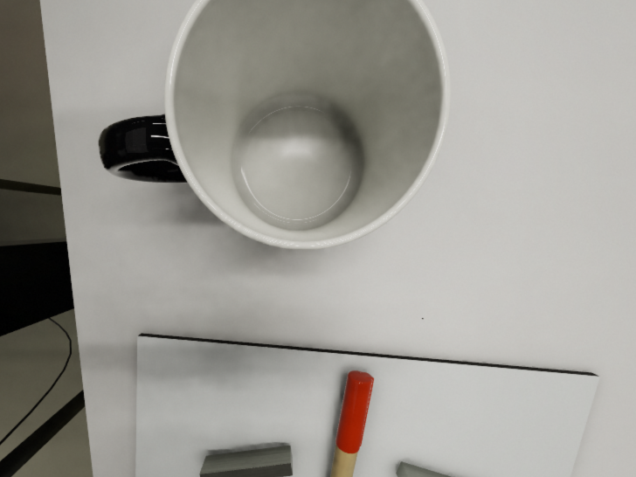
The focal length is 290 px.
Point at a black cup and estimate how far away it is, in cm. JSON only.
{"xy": [265, 127], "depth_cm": 16.8}
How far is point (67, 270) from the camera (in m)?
0.356
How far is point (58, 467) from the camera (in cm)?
104.9
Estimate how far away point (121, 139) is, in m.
0.096
